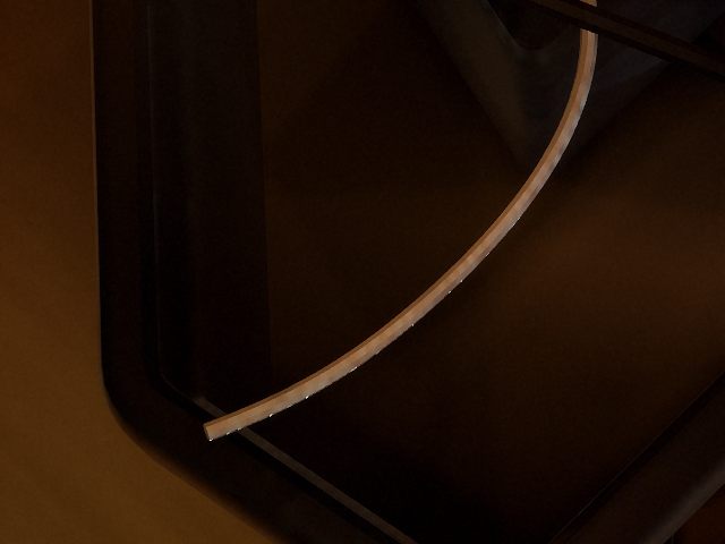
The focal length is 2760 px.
Input: does the surface at 557,153 exceed 2 m in distance from the camera
Output: No.
Input: does the surface at 468,27 exceed 0.4 m in distance from the camera
Output: Yes.
Input: does the surface at 433,16 exceed 0.39 m in distance from the camera
Output: Yes.
Input: does the surface at 509,39 exceed 0.4 m in distance from the camera
Output: Yes.
Input: does the surface at 460,52 exceed 2 m in distance from the camera
Output: No.
Input: does the surface at 707,10 exceed 1 m in distance from the camera
Output: No.
